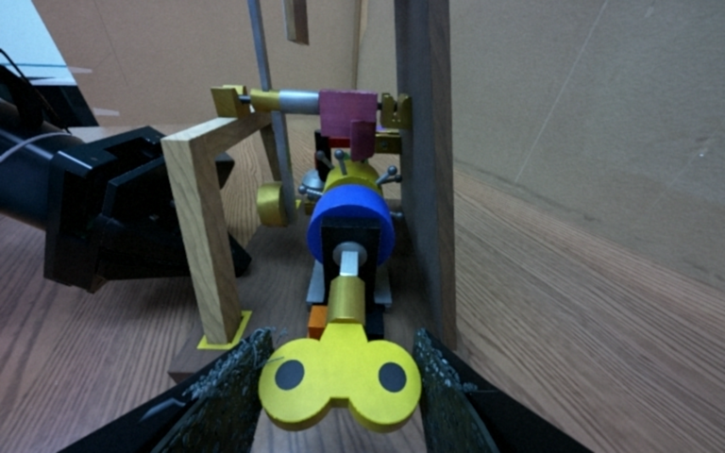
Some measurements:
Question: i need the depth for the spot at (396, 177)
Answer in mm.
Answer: 192 millimeters.

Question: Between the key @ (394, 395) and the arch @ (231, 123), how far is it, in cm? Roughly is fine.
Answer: 16 centimeters.

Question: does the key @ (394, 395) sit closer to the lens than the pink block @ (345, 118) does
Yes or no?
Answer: Yes.

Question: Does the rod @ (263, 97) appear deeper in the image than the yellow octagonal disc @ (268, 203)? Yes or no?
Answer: No.

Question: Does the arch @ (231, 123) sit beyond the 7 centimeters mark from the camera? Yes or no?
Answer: Yes.

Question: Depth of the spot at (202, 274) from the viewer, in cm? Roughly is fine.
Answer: 13 centimeters.

